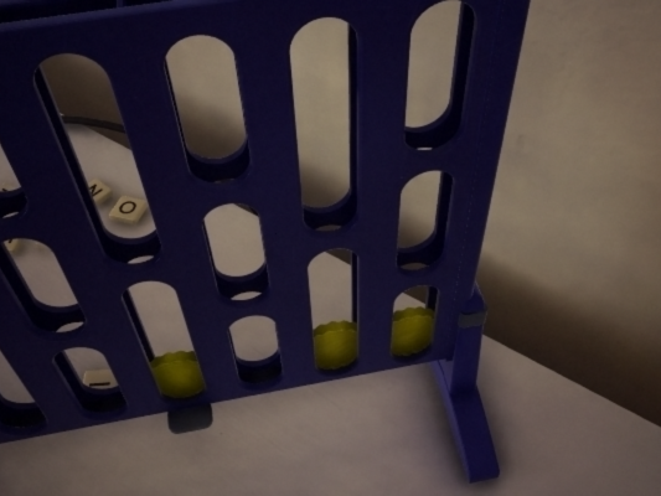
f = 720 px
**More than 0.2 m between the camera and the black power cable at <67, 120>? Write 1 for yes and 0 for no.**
1

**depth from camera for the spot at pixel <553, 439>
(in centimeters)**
36 cm from the camera.

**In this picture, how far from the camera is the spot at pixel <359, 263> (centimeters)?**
Around 27 cm.

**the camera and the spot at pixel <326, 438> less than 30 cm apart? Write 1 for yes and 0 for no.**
0

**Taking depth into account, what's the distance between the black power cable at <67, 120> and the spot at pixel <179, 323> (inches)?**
That's roughly 8 in.

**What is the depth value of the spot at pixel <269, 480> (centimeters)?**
It's about 35 cm away.

